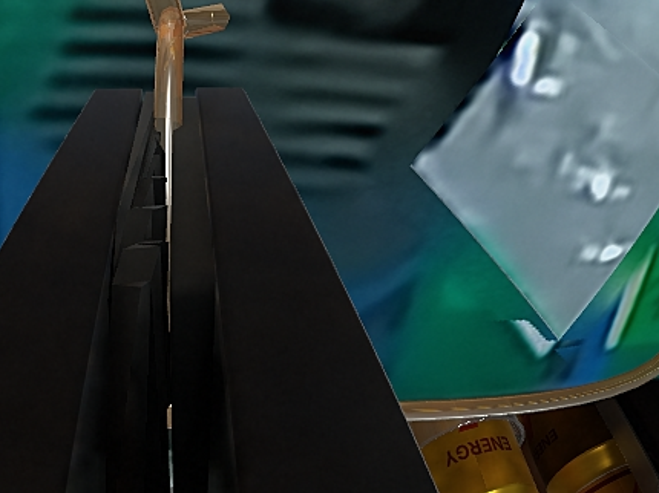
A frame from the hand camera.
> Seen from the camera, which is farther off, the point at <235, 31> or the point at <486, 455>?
the point at <486, 455>
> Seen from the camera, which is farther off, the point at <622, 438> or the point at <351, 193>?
the point at <622, 438>
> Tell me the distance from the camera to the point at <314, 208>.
about 11.5 centimetres
